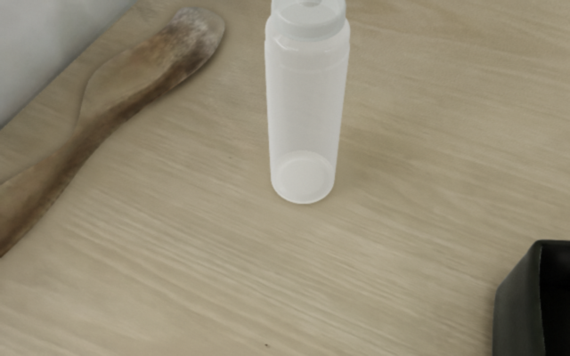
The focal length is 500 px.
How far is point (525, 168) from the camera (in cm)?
41.3
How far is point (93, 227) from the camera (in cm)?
38.2
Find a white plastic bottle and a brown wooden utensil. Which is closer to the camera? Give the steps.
White plastic bottle: pixel (305, 141), depth ≈ 33.3 cm
Brown wooden utensil: pixel (169, 57), depth ≈ 48.4 cm
Comparison: 33.3 < 48.4
Answer: white plastic bottle
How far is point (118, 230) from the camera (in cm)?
38.0
